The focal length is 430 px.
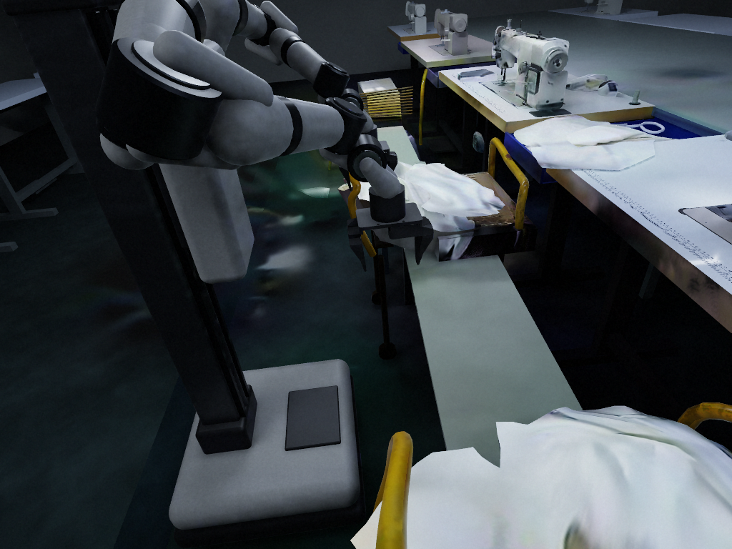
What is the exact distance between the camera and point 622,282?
4.458 feet

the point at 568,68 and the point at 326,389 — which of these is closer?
the point at 326,389

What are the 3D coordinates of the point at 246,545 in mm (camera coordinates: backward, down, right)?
(-1144, 716, -316)

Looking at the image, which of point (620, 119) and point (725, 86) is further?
point (725, 86)

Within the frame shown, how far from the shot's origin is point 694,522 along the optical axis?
19.37 inches

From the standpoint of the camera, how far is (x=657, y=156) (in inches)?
44.92

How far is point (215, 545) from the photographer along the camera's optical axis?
1152 millimetres

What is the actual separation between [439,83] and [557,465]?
2260mm

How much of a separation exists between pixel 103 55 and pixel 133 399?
1312mm

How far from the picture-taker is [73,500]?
128.8cm

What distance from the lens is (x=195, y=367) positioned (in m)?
1.016

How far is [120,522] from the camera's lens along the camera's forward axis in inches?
48.17

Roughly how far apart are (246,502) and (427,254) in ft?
2.797

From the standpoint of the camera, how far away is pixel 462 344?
1037 millimetres

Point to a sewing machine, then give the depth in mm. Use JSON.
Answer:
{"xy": [718, 219], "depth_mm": 853}

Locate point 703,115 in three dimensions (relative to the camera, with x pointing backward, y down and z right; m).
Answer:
(-1.386, -0.509, 1.080)

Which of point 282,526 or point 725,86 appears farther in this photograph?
point 725,86

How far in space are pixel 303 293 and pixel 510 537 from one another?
1616 millimetres
